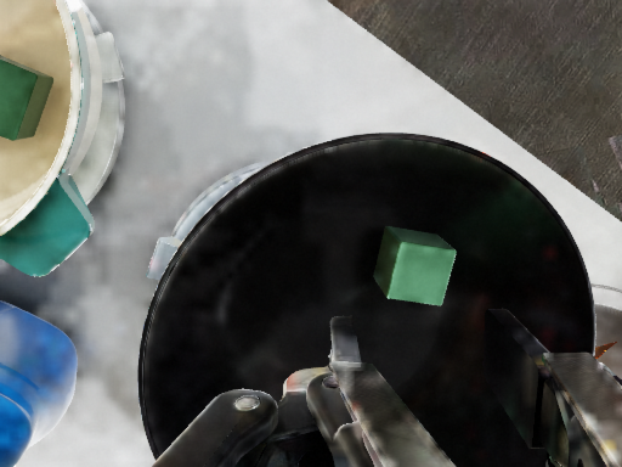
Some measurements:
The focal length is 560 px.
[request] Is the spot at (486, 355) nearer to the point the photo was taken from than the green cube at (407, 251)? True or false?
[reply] true
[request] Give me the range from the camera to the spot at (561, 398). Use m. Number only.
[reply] 0.114
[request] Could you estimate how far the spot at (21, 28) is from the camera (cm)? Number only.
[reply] 21.7
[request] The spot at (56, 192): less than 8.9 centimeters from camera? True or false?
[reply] false
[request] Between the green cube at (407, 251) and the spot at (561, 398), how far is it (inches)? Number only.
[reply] 4.8
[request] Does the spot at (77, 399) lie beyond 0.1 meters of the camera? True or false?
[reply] true
